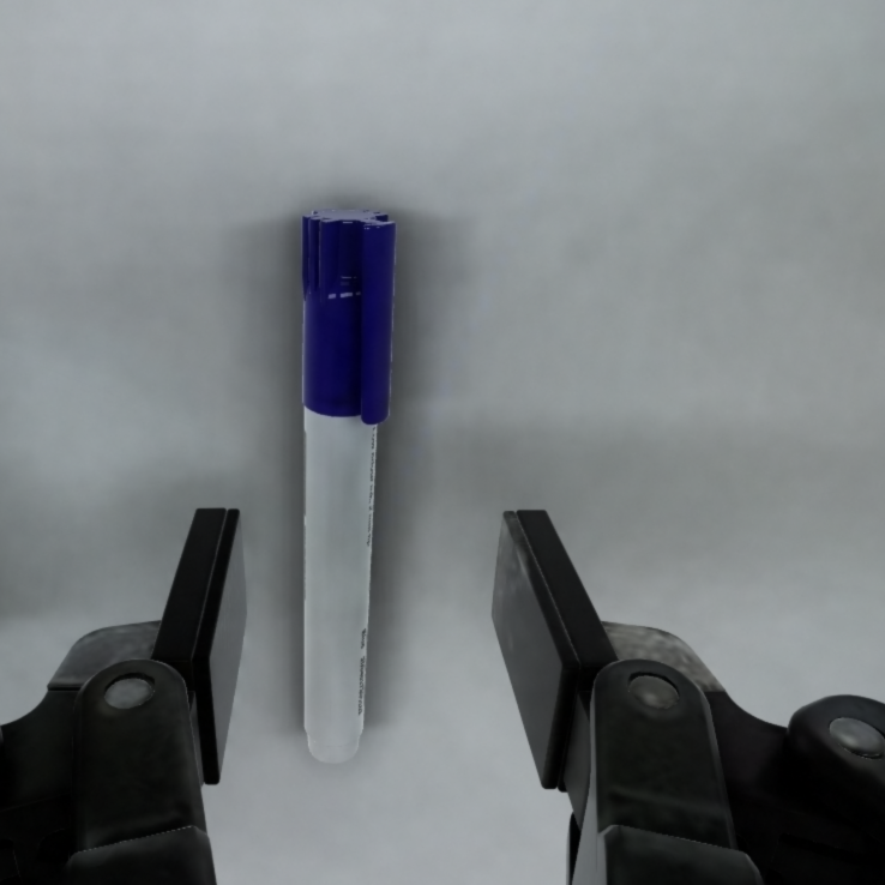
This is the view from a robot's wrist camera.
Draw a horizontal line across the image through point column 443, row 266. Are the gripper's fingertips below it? yes
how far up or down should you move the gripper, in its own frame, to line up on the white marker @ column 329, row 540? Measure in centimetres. down by 1.7 cm
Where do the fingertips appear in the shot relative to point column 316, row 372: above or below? below
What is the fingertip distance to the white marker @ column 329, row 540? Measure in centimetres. 3.5 cm
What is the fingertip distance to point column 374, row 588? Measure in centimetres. 6.1 cm
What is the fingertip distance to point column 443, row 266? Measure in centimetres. 6.2 cm
